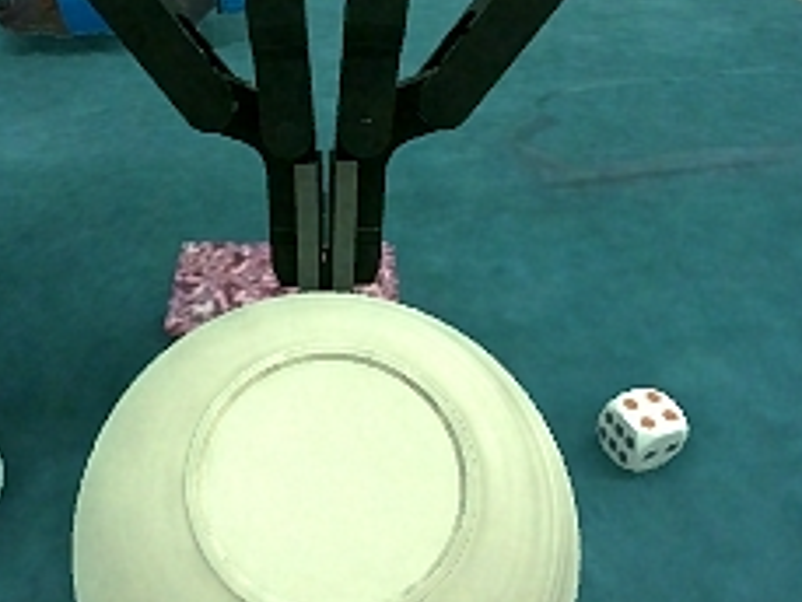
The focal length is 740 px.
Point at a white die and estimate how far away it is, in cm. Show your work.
Position in the image: (653, 435)
Opposite edges: (612, 458), (672, 399)
Apparent size = sqrt((672 - 612)^2 + (458 - 399)^2) = 84 px
Real size ≈ 2.4 cm
Distance = focal length * real size / apparent size = 740 * 2.4 / 84 = 21.1 cm
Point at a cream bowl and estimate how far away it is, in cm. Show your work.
Position in the image: (348, 474)
Opposite edges: (73, 558), (581, 558)
Apparent size = 581 - 73 = 508 px
Real size ≈ 9.4 cm
Distance = focal length * real size / apparent size = 740 * 9.4 / 508 = 13.7 cm
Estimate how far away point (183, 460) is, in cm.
12.8
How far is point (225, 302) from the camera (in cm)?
27.2
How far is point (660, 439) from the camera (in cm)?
20.5
